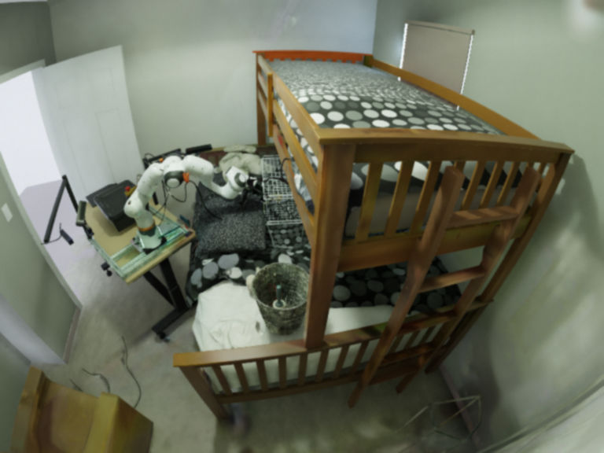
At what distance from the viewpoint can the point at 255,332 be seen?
1.354 metres

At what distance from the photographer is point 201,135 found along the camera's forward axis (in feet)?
8.807

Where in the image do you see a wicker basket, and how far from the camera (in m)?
(291,318), 1.275 m

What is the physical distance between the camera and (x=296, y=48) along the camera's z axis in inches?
92.73

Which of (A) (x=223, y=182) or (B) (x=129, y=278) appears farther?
(A) (x=223, y=182)

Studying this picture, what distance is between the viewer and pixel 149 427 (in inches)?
57.50

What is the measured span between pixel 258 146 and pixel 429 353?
7.366ft

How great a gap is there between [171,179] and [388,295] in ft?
4.290

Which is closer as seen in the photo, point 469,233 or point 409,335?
point 469,233

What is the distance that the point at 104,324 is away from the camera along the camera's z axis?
7.003ft

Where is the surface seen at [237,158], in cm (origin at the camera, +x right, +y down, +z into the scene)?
(-57.0, -60.5, 257.4)

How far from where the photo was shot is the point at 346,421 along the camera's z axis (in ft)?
5.554

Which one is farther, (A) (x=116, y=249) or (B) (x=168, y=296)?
(B) (x=168, y=296)

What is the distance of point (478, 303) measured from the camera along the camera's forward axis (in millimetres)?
1375

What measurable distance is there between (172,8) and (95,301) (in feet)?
8.915

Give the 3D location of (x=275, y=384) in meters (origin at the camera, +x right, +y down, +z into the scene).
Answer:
(-0.186, 1.113, 1.907)

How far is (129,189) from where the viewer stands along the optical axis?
1.920 metres

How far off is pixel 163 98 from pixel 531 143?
273.1 cm
